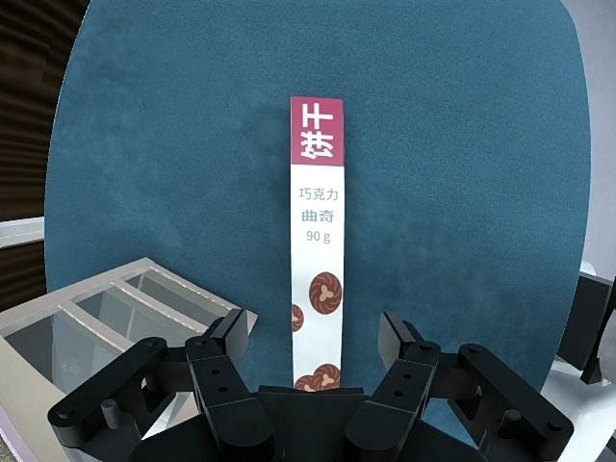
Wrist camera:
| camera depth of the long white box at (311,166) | 0.22 m |
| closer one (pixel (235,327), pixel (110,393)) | Pixel (110,393) |
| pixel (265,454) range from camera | 0.05 m |
